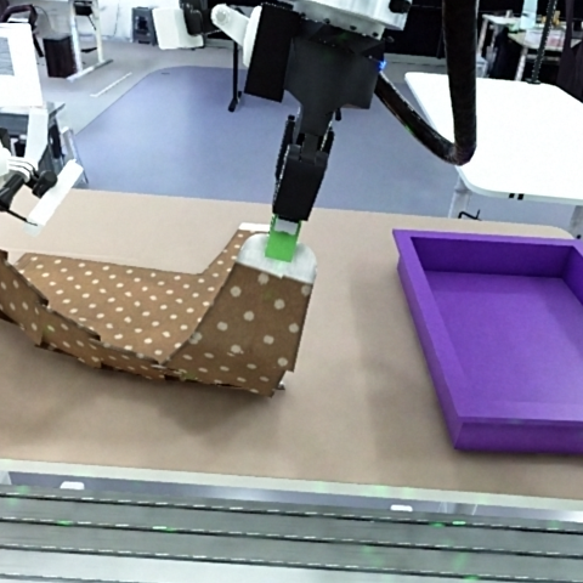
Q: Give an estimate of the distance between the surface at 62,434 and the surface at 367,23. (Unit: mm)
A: It comes to 469mm.
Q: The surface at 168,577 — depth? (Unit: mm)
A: 589mm from the camera.
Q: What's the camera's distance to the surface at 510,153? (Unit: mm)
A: The surface at 510,153 sits about 1373mm away.
